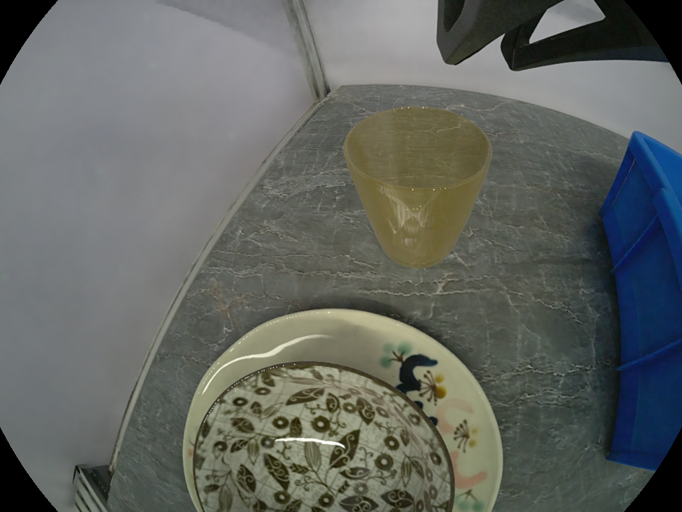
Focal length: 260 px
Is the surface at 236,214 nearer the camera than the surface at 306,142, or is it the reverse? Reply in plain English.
The nearer one is the surface at 236,214.
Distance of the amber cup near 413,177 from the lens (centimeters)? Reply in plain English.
Estimated at 19.5 centimeters.
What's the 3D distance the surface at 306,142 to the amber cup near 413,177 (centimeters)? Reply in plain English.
Straight line: 18.3 centimeters.
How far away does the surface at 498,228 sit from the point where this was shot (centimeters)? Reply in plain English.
19.4 centimeters.
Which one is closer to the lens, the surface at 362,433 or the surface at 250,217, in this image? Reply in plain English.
That's the surface at 362,433.
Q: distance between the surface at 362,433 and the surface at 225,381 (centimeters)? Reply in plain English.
My estimate is 9.7 centimeters.
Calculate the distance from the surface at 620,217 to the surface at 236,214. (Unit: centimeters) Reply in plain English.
About 38.6 centimeters.
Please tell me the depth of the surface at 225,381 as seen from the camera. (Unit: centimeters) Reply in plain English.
Its depth is about 15.4 centimeters.
